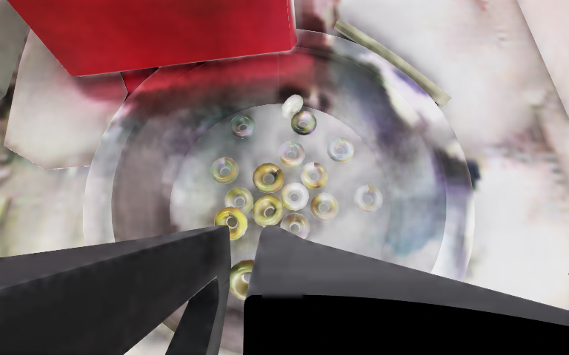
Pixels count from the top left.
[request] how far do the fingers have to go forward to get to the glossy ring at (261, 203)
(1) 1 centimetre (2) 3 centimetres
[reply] 2
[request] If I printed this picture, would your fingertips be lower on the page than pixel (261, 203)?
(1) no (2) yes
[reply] 2
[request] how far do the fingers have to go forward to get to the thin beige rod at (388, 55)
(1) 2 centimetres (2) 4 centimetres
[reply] 2
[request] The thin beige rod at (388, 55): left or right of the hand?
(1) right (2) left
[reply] 1
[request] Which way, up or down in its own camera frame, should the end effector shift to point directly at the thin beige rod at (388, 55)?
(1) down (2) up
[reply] 2
